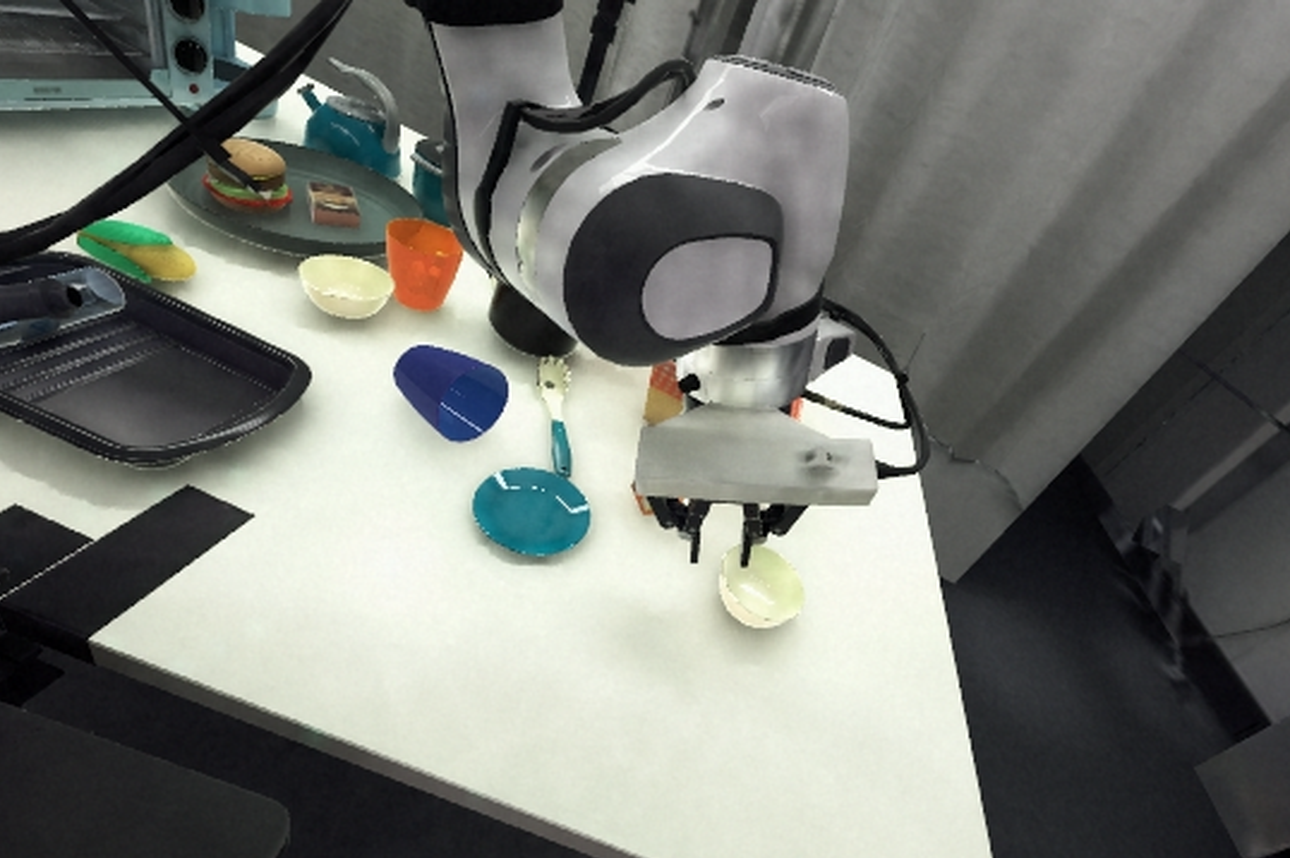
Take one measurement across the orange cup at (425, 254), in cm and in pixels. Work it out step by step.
True span: about 10.3 cm
Opposite edges: (425, 220), (425, 310)
Apparent span = 310 - 220 = 90 px
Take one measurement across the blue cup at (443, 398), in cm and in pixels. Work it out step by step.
True span: about 6.8 cm
Opposite edges: (431, 423), (465, 354)
Apparent span = sqrt((465 - 431)^2 + (423 - 354)^2) = 77 px
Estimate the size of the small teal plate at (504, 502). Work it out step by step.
True span: about 9.9 cm
Opposite edges: (472, 511), (589, 511)
Apparent span = 589 - 472 = 117 px
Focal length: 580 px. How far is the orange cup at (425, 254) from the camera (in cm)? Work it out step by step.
Distance from the camera = focal length * true span / apparent span = 580 * 10.3 / 90 = 66.4 cm
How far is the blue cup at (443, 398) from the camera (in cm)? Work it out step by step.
Distance from the camera = focal length * true span / apparent span = 580 * 6.8 / 77 = 51.2 cm
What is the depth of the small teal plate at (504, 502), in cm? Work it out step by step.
Distance from the camera = focal length * true span / apparent span = 580 * 9.9 / 117 = 49.1 cm
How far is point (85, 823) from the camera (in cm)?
25.5
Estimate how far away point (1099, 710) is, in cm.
186.0
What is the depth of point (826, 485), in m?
0.310
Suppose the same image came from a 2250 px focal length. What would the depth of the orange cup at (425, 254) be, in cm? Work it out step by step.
Distance from the camera = focal length * true span / apparent span = 2250 * 10.3 / 90 = 257.5 cm
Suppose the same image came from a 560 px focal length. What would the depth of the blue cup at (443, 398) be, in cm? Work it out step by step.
Distance from the camera = focal length * true span / apparent span = 560 * 6.8 / 77 = 49.5 cm
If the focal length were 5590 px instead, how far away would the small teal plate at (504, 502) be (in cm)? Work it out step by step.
Distance from the camera = focal length * true span / apparent span = 5590 * 9.9 / 117 = 473.0 cm
